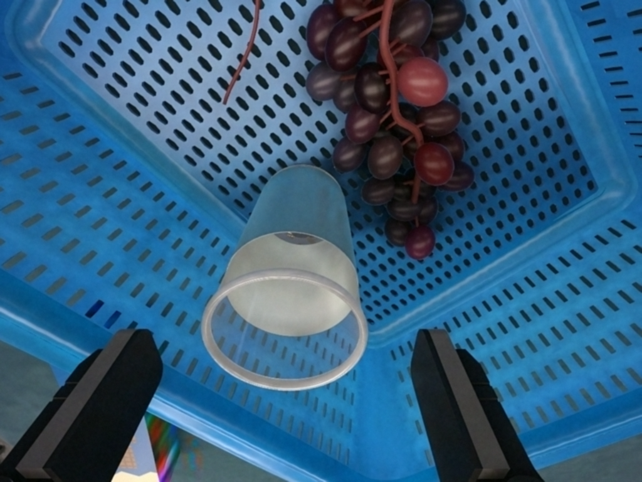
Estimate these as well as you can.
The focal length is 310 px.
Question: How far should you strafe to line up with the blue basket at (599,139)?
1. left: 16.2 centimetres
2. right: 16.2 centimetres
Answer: 2

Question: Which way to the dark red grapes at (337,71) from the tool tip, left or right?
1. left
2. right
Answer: 2

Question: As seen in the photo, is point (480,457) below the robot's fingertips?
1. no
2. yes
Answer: 2

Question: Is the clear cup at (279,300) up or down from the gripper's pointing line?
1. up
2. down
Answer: 2

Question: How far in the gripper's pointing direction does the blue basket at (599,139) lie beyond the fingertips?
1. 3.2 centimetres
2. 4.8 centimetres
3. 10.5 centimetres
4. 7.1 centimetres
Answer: 3

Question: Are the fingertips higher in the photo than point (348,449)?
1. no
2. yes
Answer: 2

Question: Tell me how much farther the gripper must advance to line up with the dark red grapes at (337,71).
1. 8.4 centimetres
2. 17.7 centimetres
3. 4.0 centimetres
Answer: 1

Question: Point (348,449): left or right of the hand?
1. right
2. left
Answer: 1

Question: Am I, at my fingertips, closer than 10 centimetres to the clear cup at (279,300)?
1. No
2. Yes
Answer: 2

